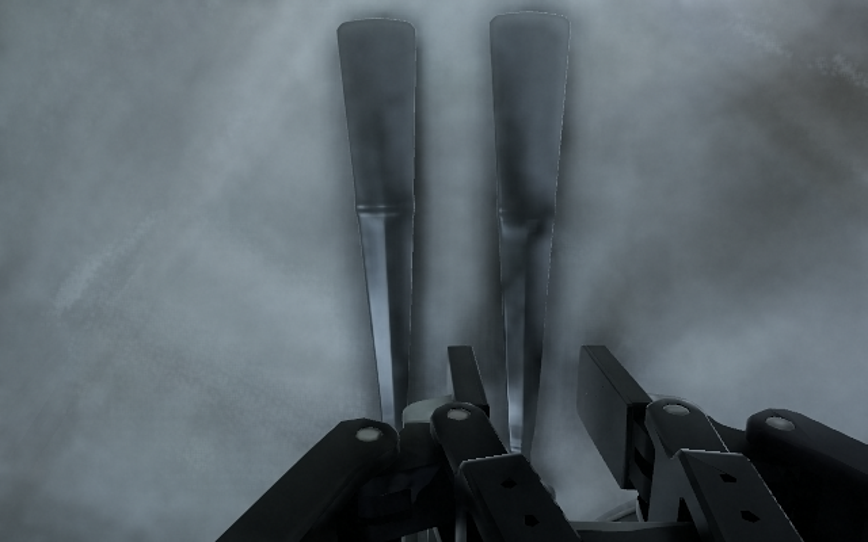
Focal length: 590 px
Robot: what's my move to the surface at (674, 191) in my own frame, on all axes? Should be 42 millimetres right, 52 millimetres up and 8 millimetres forward.
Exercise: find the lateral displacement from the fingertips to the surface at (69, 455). Looks like 134 millimetres left.
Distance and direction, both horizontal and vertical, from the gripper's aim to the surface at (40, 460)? Slide 142 millimetres left and 26 millimetres down.
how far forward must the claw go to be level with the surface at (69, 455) I'd say 7 millimetres.
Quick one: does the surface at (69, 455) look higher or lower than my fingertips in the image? The surface at (69, 455) is lower in the image.
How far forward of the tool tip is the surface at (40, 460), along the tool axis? 6 millimetres along the approach axis.
